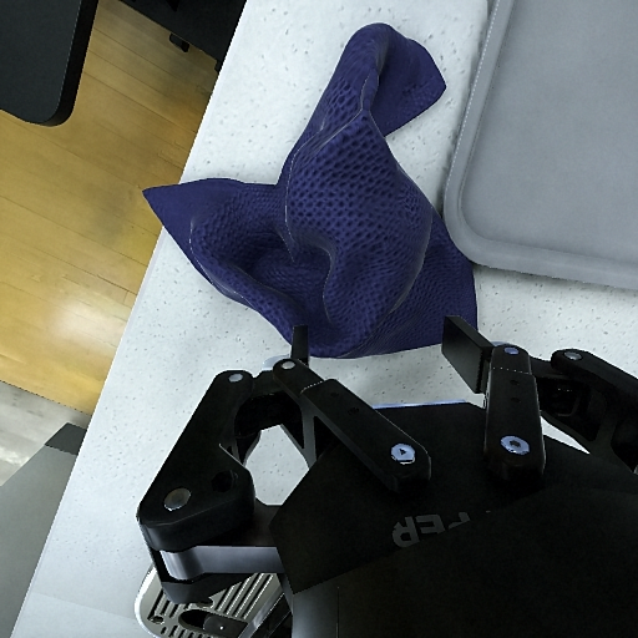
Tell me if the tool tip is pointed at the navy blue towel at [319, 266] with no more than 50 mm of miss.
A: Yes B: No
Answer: A
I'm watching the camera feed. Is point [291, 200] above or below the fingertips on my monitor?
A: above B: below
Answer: A
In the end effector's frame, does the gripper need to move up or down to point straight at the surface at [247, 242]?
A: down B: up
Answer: B
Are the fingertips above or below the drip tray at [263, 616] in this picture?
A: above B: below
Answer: A
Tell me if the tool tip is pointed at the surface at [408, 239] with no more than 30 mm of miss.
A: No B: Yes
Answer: A
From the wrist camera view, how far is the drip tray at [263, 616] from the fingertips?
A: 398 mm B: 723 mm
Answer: A
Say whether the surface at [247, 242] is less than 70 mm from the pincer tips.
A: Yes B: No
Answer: B
